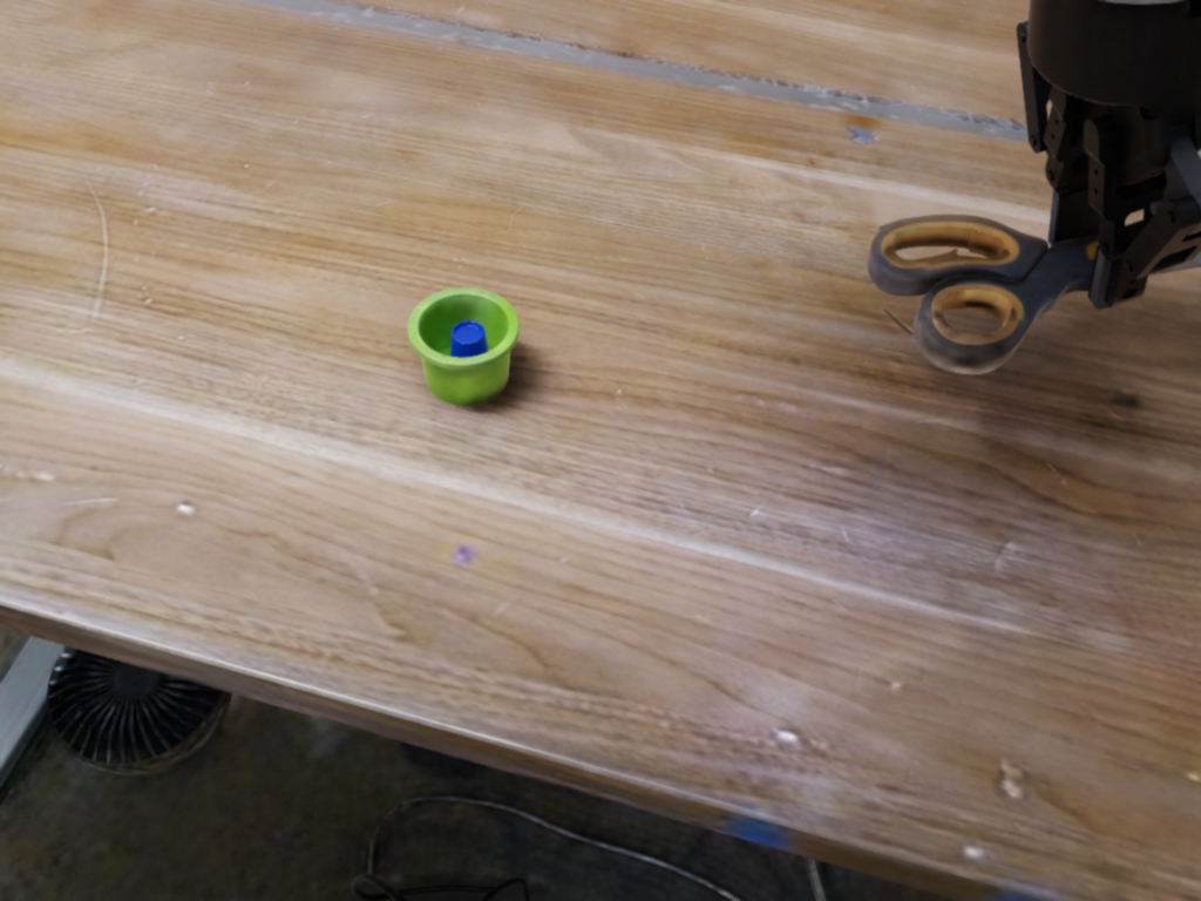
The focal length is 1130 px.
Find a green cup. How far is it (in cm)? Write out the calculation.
Pixel: (431, 330)
Opposite edges: (463, 287), (463, 405)
Span in pixels = 405 - 287 = 118 px
Real span ≈ 5.7 cm
Distance from the camera = focal length · real span / span in pixels = 1130 · 5.7 / 118 = 54.6 cm
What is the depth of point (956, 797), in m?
0.426
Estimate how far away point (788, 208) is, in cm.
64.5
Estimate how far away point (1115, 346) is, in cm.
58.4
